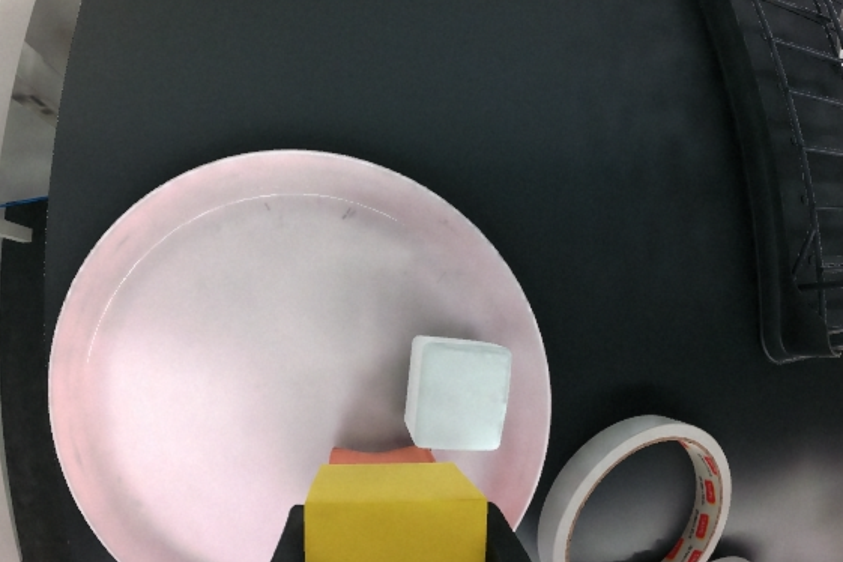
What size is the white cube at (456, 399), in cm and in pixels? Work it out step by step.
Actual span ≈ 3.4 cm
Endpoints: (452, 449), (463, 339)
Apparent span = √((463 - 452)² + (449 - 339)²) = 111 px
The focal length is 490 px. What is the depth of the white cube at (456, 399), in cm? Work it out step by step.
Distance from the camera = focal length · actual span / apparent span = 490 · 3.4 / 111 = 15.0 cm
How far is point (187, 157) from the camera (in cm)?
18.3
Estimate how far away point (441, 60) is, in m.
0.187
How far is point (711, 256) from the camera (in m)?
0.182
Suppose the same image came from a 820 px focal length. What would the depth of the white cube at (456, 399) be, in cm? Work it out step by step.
Distance from the camera = focal length · actual span / apparent span = 820 · 3.4 / 111 = 25.1 cm
